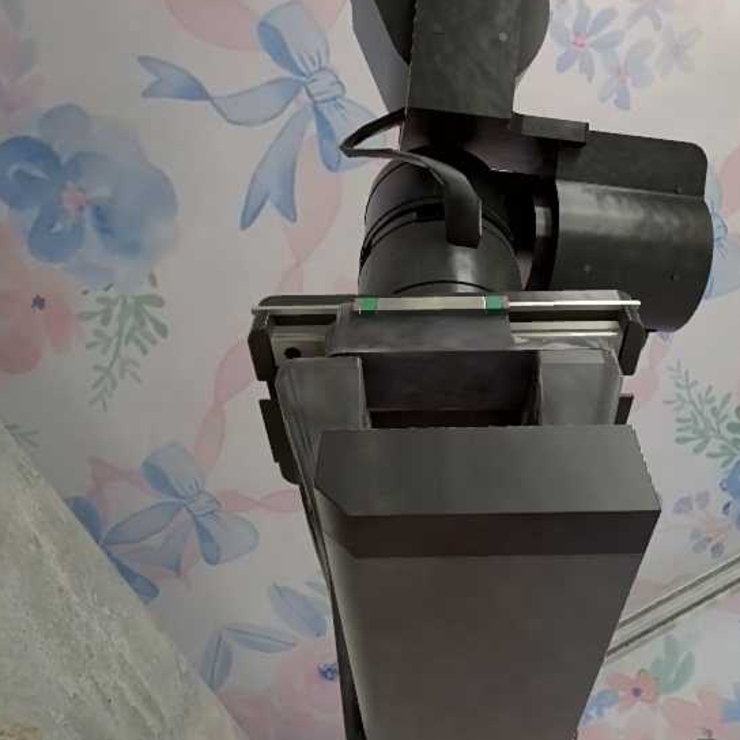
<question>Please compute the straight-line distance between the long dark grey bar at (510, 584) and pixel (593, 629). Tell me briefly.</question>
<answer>About 16 millimetres, straight-line.</answer>
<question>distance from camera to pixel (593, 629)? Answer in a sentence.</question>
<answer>Pixel (593, 629) sits about 78 millimetres away.</answer>
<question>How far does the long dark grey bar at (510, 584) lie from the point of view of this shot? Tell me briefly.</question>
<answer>Depth: 71 millimetres.</answer>
